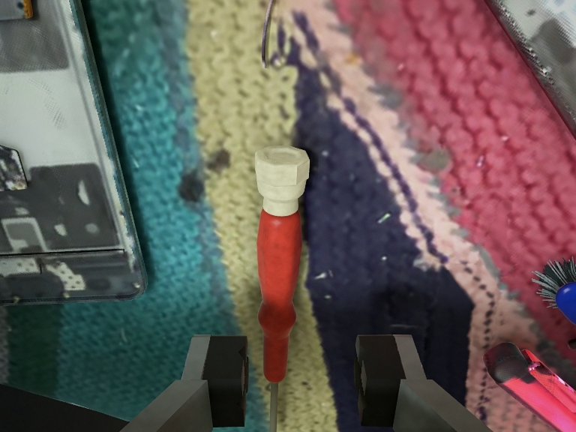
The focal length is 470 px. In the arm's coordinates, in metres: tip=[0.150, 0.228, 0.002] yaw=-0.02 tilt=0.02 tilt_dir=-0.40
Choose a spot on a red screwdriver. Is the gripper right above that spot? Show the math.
Red screwdriver: at (275, 229)
Spot straight below the gripper: (297, 274)
Gap right in the image: about -0.008 m
Gap up in the image: about 0.027 m
Image right, in the arm's axes = (cos(yaw), sin(yaw)) = (cos(-0.02), sin(-0.02)) = (1.000, -0.020)
Image up, in the arm's axes = (-sin(yaw), cos(yaw)) = (0.020, 1.000)
Move = gap right * image right + gap up * image up = -0.008 * (1.000, -0.020) + 0.027 * (0.020, 1.000) = (-0.007, 0.027) m
Target = tip + move = (0.150, 0.228) + (-0.007, 0.027) = (0.143, 0.255) m
Distance to move = sqrt((-0.007)^2 + 0.027^2) = 0.028 m
Lined up (within 0.02 m)? 0.028 >= 0.02, so no
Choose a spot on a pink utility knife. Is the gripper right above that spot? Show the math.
Pink utility knife: at (562, 414)
Spot straight below the gripper: (297, 274)
Gap right in the image: about 0.107 m
Gap up in the image: about -0.063 m
Image right, in the arm's axes = (cos(yaw), sin(yaw)) = (cos(-0.02), sin(-0.02)) = (1.000, -0.020)
Image up, in the arm's axes = (-sin(yaw), cos(yaw)) = (0.020, 1.000)
Move = gap right * image right + gap up * image up = 0.107 * (1.000, -0.020) + (-0.063) * (0.020, 1.000) = (0.106, -0.065) m
Target = tip + move = (0.150, 0.228) + (0.106, -0.065) = (0.256, 0.163) m
Distance to move = sqrt(0.106^2 + (-0.065)^2) = 0.124 m
Lined up (within 0.02 m)? 0.124 >= 0.02, so no
